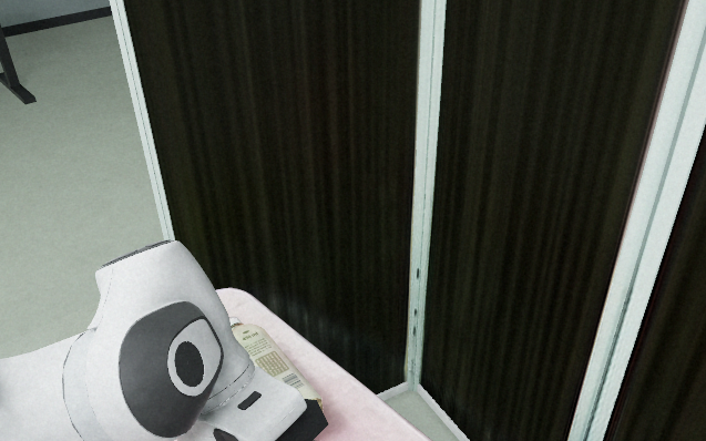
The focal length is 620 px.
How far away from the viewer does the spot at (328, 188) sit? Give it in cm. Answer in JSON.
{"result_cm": 131.4}

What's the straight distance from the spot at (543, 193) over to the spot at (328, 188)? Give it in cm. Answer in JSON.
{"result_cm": 44.4}

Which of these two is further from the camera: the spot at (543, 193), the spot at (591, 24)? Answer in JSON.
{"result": "spot at (543, 193)"}

